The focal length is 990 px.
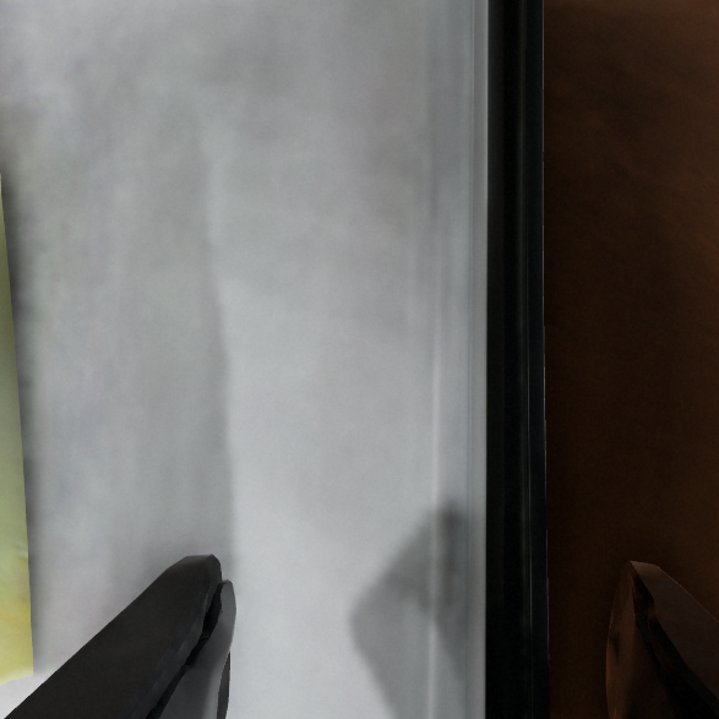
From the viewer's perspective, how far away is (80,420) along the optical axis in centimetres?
12.3

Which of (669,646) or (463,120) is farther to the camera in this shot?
(463,120)

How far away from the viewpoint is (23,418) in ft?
0.410

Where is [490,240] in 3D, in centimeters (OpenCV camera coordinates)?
(1.1, -1.0, 8.3)

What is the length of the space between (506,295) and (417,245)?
0.098 feet

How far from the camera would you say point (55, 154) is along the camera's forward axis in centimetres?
13.1

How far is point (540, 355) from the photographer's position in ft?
0.256

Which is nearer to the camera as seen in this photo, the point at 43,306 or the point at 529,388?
the point at 529,388

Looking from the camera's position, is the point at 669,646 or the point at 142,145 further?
the point at 142,145

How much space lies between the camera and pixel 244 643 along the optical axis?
0.372 feet

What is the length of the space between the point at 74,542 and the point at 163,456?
0.049 feet

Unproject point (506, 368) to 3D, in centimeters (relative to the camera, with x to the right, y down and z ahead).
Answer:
(1.3, 0.1, 8.8)

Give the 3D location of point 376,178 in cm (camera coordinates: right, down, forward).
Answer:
(0.2, -2.2, 12.0)

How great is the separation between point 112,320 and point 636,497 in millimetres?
68

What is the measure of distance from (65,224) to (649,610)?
0.087 meters

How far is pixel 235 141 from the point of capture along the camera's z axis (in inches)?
4.92

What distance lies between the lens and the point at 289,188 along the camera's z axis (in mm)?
122

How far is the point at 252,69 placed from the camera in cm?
12.6

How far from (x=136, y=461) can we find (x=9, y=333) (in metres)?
0.024

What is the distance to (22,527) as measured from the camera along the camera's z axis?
0.121m

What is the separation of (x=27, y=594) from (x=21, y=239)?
0.045 metres
